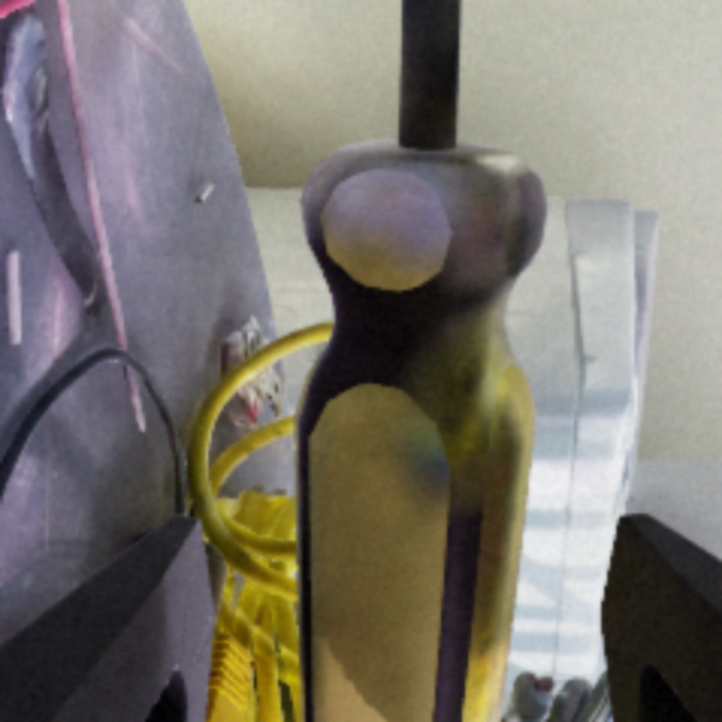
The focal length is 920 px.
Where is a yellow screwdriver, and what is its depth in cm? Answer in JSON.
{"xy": [427, 342], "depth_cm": 5.9}
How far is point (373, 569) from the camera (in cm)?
6.2
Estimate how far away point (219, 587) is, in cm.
30.3
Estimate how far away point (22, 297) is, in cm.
25.2
